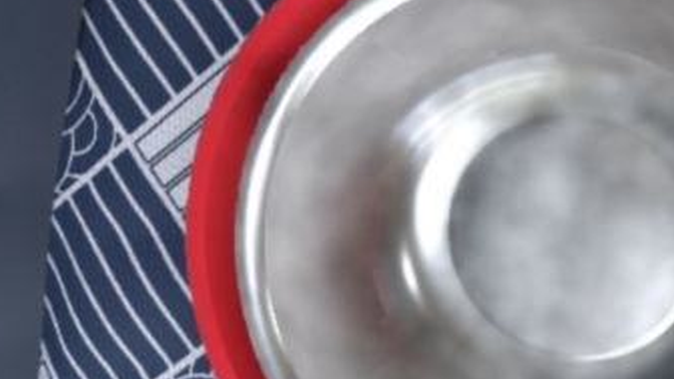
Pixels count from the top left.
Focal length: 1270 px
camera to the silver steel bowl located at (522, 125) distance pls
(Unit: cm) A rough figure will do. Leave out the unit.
39
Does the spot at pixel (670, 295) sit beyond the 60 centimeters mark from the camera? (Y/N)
N
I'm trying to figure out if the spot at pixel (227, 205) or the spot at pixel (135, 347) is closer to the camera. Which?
spot at pixel (227, 205)
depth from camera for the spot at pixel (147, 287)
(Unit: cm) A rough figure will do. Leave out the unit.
45
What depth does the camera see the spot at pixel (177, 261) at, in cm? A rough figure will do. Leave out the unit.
44
